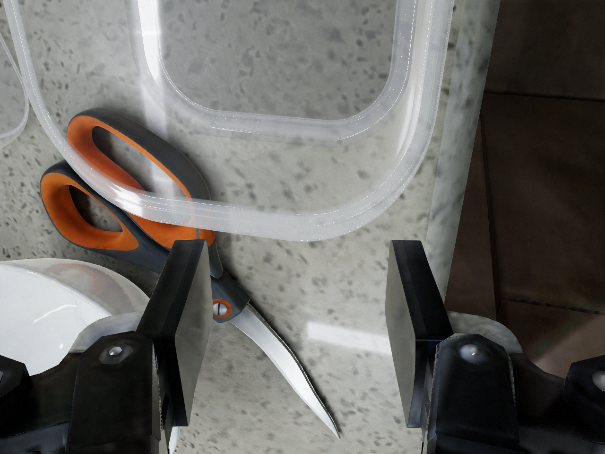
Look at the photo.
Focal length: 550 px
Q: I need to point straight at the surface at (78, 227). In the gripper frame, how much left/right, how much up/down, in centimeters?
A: Left 10.7 cm / down 5.0 cm.
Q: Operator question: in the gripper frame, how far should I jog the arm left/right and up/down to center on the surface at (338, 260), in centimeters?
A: Right 1.7 cm / down 5.5 cm.
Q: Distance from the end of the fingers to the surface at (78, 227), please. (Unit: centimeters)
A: 16.9 cm.
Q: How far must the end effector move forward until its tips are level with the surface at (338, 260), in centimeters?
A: 9.9 cm.
